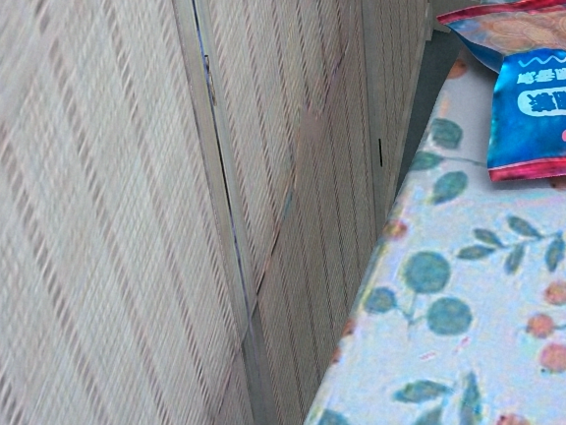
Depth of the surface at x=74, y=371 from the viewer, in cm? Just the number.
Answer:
72.7
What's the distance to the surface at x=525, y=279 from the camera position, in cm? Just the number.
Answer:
95.9
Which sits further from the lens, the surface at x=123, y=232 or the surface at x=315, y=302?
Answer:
surface at x=315, y=302
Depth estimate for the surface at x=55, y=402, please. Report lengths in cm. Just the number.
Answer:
70.6
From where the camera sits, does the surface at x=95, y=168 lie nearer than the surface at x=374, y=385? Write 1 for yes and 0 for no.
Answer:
1
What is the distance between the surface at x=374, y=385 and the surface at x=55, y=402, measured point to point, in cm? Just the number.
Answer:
27.5
